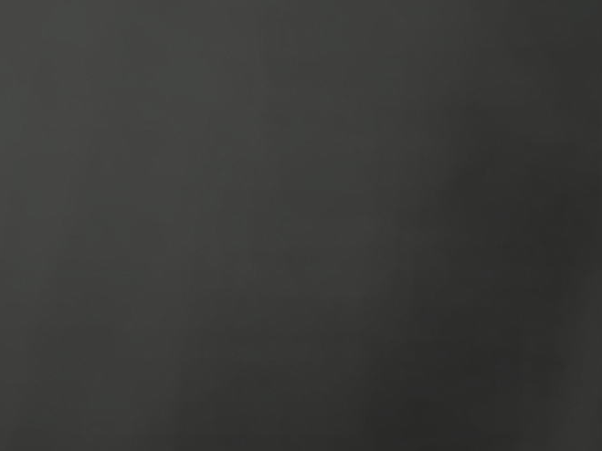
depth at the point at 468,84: 117 millimeters
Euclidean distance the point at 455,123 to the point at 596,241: 23 millimeters
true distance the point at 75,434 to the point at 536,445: 59 millimeters
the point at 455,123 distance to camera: 118 millimeters
